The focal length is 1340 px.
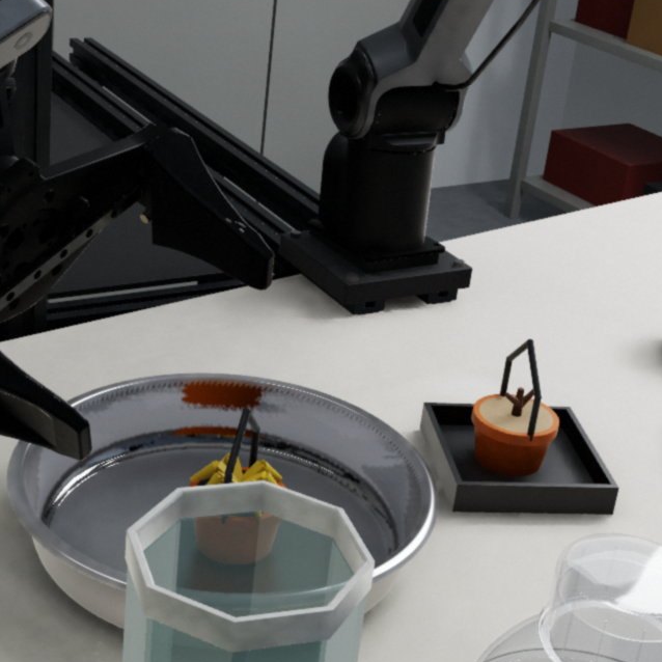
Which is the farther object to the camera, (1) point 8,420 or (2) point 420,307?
(2) point 420,307

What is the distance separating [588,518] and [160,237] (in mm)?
381

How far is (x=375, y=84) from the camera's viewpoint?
3.306 ft

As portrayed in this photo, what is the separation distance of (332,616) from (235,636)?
0.032 m

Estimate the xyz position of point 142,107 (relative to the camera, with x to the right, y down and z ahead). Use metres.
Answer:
(-0.220, -0.261, 1.559)

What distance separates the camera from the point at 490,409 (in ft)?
2.837

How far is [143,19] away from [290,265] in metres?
1.375

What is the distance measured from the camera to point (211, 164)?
1.422 metres

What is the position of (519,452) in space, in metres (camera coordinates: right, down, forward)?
(0.119, 0.077, 0.846)

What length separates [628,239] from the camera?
1.304 metres

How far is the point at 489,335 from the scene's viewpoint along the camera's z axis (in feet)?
3.490

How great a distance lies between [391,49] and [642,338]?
0.314 m

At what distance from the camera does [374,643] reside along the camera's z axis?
698 millimetres

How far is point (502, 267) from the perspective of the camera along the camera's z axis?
120.1 cm

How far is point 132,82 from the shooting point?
1.577 metres

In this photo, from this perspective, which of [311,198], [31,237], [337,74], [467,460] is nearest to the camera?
[31,237]

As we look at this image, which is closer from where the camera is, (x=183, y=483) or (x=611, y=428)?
(x=183, y=483)
